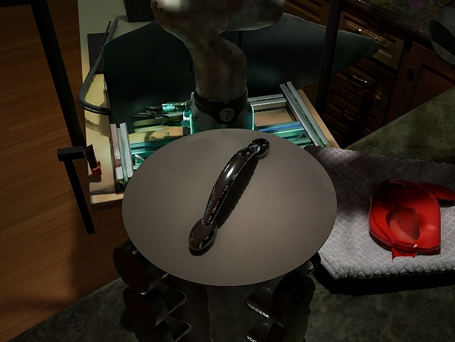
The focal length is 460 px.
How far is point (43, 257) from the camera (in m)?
1.811
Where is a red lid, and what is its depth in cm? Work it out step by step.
Position in the image: (409, 228)
Edge pixels: (368, 215), (440, 226)
Apparent size = √((440 − 368)² + (226 − 215)²) = 73 px
Physical size ≈ 12.5 cm
Distance = focal length × physical size ÷ apparent size = 460 × 12.5 ÷ 73 = 78.8 cm
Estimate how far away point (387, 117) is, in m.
1.788
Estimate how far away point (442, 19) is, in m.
0.753
